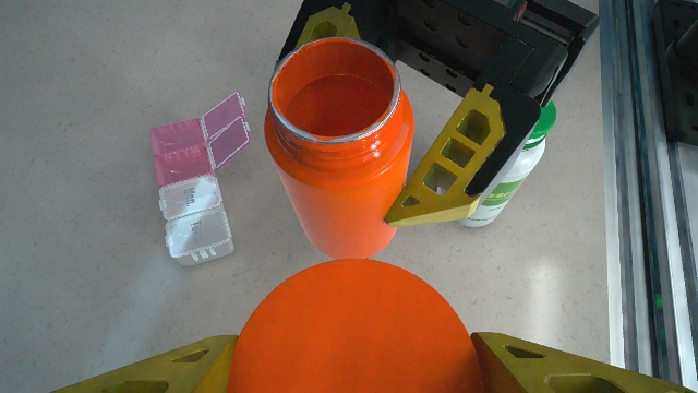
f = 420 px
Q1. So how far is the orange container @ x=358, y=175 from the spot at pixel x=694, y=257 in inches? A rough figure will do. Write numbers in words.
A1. Twelve inches

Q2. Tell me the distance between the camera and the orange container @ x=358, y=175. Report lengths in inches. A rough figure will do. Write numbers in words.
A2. Five inches

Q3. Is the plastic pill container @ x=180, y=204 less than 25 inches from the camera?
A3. Yes

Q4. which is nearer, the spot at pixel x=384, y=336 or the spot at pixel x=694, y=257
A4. The spot at pixel x=384, y=336

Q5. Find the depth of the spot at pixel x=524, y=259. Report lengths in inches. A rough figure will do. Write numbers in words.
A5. Twelve inches

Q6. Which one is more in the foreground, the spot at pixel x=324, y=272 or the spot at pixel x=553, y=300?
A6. The spot at pixel x=324, y=272

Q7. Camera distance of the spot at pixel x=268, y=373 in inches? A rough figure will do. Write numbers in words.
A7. Three inches

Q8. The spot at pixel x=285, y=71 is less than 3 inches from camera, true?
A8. No

